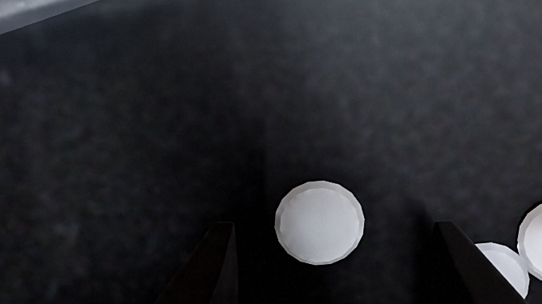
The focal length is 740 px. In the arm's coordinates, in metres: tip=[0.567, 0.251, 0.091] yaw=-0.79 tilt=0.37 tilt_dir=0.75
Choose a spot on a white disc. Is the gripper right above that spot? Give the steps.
White disc: pixel (303, 219)
Going straight down, the gripper lands at: (330, 219)
Offset right in the picture ~ -0.005 m
Offset up in the picture ~ -0.001 m
Picture right, in the arm's axes = (cos(yaw), sin(yaw)) = (cos(-0.79), sin(-0.79)) = (0.704, -0.710)
Picture up, in the arm's axes = (-sin(yaw), cos(yaw)) = (0.710, 0.704)
Move = offset right * picture right + offset up * picture up = -0.005 * (0.704, -0.710) + (-0.001) * (0.710, 0.704) = (-0.004, 0.003) m
Target = tip + move = (0.567, 0.251) + (-0.004, 0.003) = (0.563, 0.254) m
Distance to move = sqrt((-0.004)**2 + 0.003**2) = 0.005 m
Lined up (within 0.02 m)? 0.005 < 0.02, so yes
